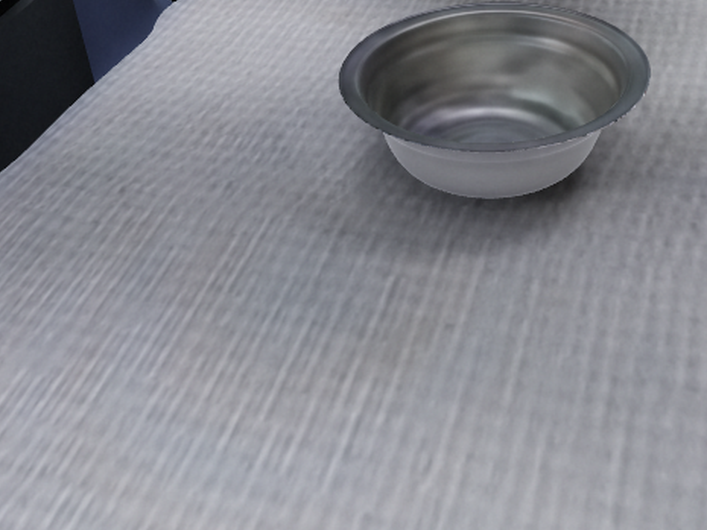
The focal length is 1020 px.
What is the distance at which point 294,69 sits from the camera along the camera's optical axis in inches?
21.85

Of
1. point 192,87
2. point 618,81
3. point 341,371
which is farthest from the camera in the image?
point 192,87

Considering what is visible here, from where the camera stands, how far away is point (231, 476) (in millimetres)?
337

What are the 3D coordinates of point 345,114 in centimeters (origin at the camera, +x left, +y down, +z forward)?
(0.4, -7.6, 51.3)

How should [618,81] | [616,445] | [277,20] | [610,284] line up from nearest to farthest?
[616,445]
[610,284]
[618,81]
[277,20]

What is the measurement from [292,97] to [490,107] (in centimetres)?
10.3

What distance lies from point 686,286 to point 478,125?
0.143 m

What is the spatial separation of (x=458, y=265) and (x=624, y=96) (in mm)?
97

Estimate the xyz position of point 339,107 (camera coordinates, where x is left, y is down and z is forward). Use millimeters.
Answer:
(7, -81, 519)

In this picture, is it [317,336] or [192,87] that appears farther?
[192,87]

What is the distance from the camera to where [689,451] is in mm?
331

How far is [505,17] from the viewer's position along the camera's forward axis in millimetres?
490

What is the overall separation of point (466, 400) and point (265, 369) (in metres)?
0.074

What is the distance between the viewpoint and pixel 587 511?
12.44 inches

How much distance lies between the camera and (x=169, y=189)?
18.62 inches

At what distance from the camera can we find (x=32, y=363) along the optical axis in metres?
0.387

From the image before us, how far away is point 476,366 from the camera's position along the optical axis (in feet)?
1.207

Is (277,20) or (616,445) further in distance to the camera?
(277,20)

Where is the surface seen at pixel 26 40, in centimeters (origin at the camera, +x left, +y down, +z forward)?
(21.4, -14.7, 66.1)

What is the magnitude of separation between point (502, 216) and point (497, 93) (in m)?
0.091

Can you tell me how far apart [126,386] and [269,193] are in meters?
0.127

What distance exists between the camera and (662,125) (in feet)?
1.581
